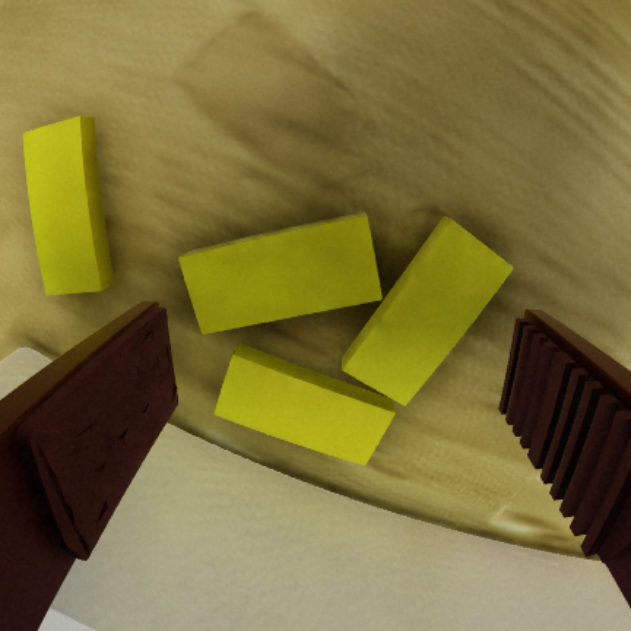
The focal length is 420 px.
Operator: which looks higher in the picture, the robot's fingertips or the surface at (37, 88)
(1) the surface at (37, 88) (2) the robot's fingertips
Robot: (1)
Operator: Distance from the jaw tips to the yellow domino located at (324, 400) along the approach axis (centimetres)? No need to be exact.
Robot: 2 centimeters
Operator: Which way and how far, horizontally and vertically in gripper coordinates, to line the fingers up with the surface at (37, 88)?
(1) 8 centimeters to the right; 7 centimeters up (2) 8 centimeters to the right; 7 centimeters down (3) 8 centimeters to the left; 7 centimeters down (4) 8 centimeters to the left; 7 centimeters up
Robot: (4)
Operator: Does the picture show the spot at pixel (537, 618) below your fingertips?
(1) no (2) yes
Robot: (2)
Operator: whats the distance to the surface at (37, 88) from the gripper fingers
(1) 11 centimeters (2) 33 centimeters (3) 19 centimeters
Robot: (1)
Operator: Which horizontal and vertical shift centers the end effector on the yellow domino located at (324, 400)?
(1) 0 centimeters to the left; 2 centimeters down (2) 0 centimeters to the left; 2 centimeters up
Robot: (1)
